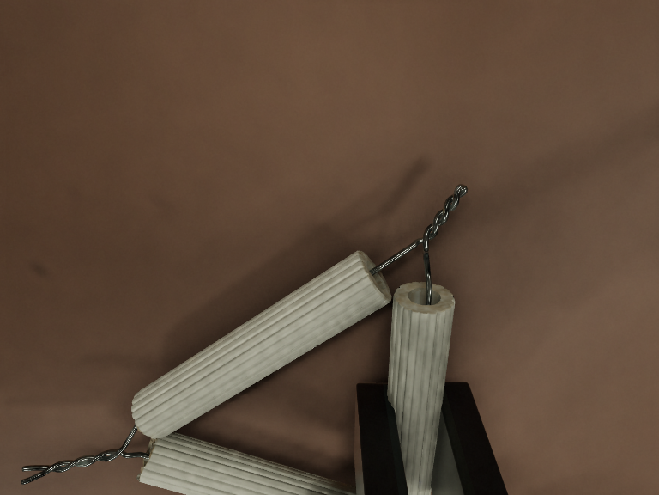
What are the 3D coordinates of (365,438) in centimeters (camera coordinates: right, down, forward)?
(0.6, 3.3, 8.7)

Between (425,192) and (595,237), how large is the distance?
1.32 inches

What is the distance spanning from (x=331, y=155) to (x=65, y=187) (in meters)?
0.048

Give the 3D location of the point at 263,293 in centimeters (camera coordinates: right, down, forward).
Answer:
(-1.3, 0.9, 9.8)

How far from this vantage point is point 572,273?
3.80 inches

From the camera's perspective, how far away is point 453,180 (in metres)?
0.088

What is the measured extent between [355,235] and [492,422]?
0.056m

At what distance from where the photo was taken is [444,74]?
0.081 meters

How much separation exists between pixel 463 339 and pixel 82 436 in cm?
8.8

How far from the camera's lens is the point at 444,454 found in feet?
0.299

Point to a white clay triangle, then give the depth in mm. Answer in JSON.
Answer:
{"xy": [414, 362], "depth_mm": 86}

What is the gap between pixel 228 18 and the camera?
0.077 meters

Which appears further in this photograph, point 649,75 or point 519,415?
point 519,415

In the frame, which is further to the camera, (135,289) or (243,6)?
(135,289)

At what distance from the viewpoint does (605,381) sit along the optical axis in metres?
0.108

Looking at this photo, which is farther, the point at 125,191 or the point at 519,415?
the point at 519,415

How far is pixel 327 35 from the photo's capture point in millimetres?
78

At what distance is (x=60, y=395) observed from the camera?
0.359 ft
